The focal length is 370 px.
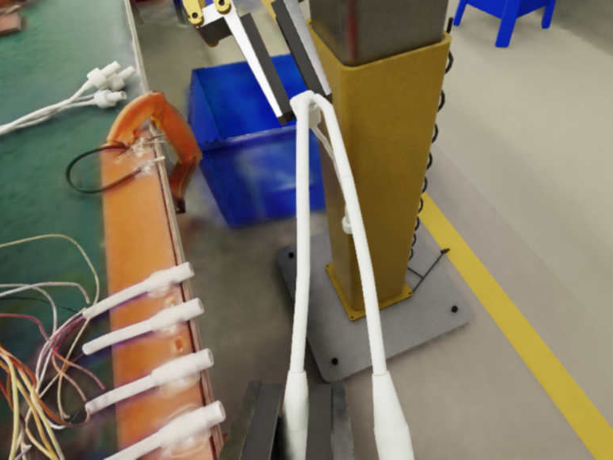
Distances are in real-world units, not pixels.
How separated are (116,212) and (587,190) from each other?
56.67 inches

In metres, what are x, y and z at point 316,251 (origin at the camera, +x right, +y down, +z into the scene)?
(0.034, 0.067, 1.163)

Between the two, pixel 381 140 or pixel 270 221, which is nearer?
pixel 381 140

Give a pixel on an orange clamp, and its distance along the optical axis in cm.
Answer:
(116,136), 40.0 cm

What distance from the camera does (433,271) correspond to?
42.11 inches

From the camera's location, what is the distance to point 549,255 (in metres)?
1.091

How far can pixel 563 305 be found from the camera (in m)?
0.994

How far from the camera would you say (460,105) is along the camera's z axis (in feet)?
5.135

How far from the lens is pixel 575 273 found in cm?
104.6

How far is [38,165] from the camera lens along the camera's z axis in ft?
1.370

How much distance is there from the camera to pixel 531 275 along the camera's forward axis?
1.061 m

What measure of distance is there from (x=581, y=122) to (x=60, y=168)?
68.39 inches

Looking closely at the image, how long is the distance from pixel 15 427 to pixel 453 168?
4.610 ft

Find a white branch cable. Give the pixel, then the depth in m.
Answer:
(300,149), 0.144 m

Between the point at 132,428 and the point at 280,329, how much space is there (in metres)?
0.841

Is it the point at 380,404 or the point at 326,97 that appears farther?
the point at 326,97

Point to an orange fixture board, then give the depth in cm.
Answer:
(146, 388), 24.7 cm

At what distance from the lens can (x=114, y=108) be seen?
18.47 inches

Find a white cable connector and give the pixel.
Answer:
(391, 414)

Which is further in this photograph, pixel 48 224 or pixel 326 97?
pixel 48 224

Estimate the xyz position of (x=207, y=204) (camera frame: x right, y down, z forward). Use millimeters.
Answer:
(-364, -93, 1391)
